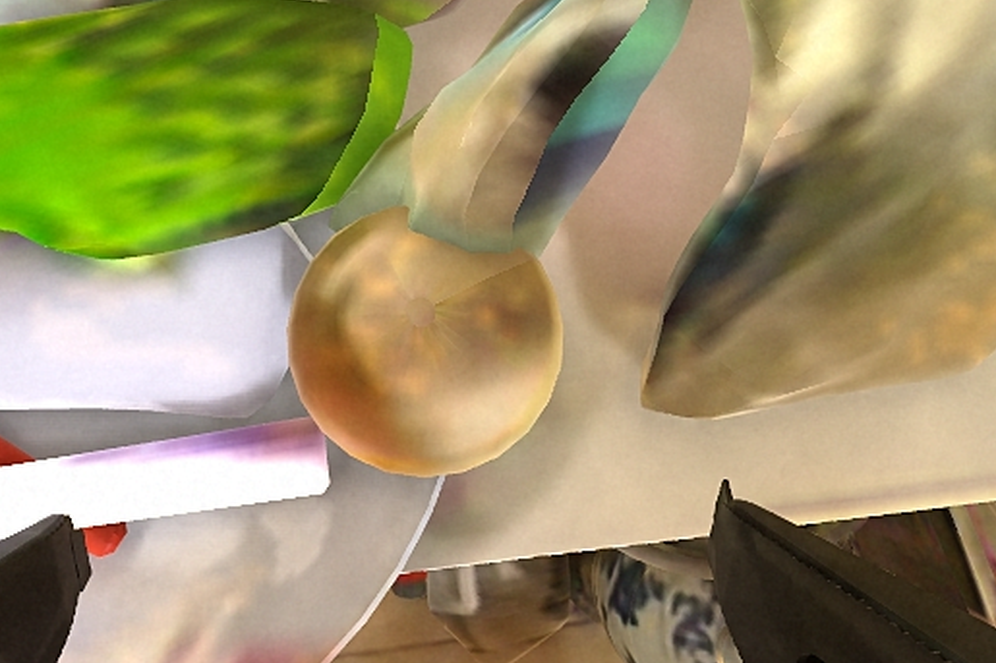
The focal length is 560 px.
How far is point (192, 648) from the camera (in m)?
0.12
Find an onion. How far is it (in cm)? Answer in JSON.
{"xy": [376, 312], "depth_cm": 10.7}
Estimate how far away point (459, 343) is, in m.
0.11
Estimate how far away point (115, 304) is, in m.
0.13
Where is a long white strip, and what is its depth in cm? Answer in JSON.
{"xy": [161, 474], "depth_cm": 12.9}
